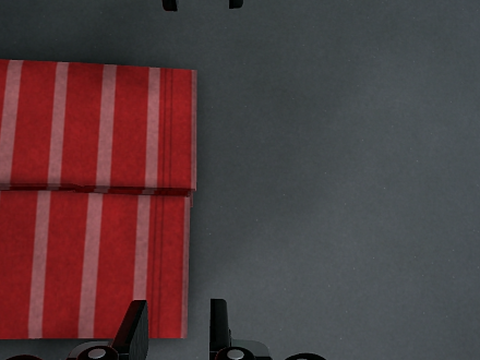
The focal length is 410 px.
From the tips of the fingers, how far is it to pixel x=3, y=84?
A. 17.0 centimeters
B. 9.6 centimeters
A.
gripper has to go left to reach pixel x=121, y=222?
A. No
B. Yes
B.
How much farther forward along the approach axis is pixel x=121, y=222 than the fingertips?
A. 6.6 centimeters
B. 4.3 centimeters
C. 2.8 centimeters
A.
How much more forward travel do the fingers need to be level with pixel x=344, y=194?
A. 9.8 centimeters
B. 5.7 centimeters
A.
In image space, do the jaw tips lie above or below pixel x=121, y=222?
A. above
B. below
B.
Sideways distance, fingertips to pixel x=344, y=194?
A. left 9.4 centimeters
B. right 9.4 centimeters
B.
